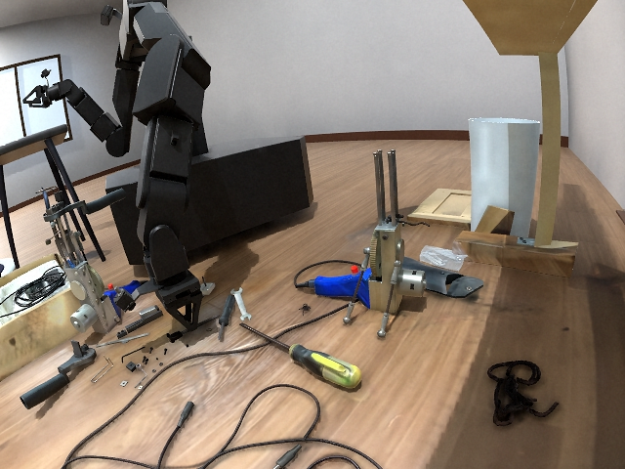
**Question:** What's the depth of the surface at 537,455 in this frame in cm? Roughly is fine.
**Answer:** 22 cm

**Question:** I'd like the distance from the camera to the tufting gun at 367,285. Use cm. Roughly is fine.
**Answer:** 51 cm

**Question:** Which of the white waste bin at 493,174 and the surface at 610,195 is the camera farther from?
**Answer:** The surface at 610,195

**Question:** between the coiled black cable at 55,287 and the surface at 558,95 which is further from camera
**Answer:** The coiled black cable at 55,287

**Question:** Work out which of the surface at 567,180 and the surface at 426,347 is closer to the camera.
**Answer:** The surface at 426,347

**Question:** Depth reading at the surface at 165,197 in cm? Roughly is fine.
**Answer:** 44 cm

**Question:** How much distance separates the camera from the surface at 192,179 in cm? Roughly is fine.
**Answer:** 74 cm

